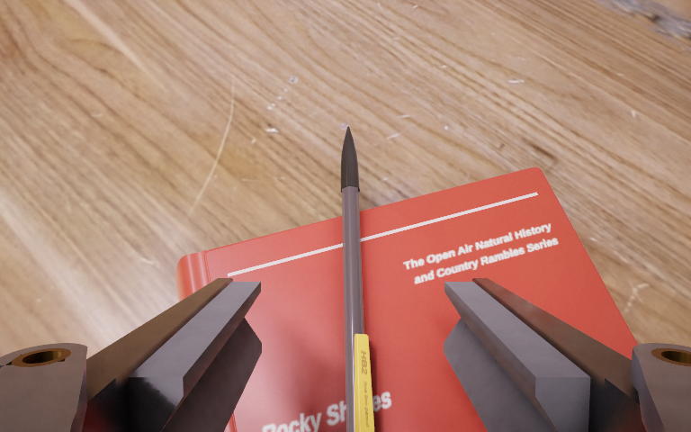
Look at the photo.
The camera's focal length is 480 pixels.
1. How far do the arm's fingertips sit from the mechanical pencil at (354,364) (millimeters)? Return JSON.
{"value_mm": 41}
2. Where is the spot at pixel (399,31) left-right relative to the gripper fingers, and how far (millimeters)? Return JSON. Use signs: + is right.
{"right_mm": 31}
3. Where do I need to move, side to side and up and down, to be pointing at the spot at pixel (359,154) (millimeters)? Return JSON. Count right and up as positive.
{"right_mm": 6, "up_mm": 49}
4. Can you tell me the distance from the gripper's fingers to the spot at pixel (354,336) (millimeters)? Return JSON.
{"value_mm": 40}
5. Find the gripper-frame vertical offset from the pointing axis to the spot at pixel (399,31). Report lengths in millimeters. Return JSON. Count up as positive.
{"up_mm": 127}
6. What's the forward offset of the spot at pixel (399,31) from the fingertips along the tool axis (millimeters)? Return JSON.
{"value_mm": 180}
7. What's the along-axis gap between the gripper tips and the spot at pixel (359,154) (millimeters)? Return JSON.
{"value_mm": 133}
